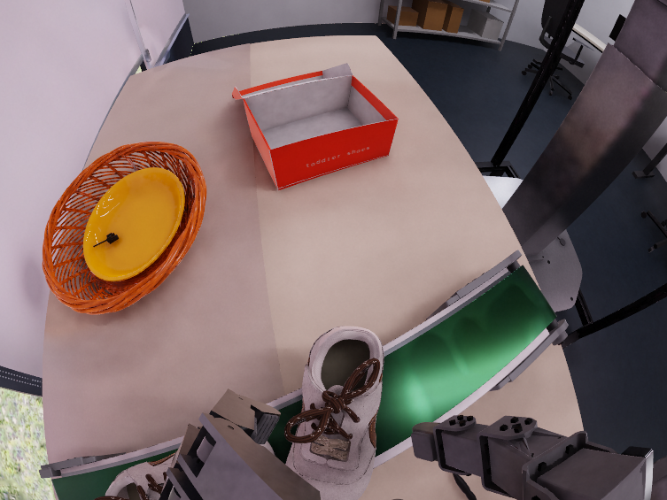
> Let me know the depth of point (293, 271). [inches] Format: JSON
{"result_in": 15.5}
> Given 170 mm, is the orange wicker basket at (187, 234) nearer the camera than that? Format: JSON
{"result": false}
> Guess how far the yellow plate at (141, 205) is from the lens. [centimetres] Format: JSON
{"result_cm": 41.8}
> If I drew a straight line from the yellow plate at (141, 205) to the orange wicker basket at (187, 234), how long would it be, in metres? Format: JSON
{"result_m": 0.170}
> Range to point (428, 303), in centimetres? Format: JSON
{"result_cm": 37.8}
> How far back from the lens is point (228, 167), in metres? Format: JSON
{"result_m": 0.481}
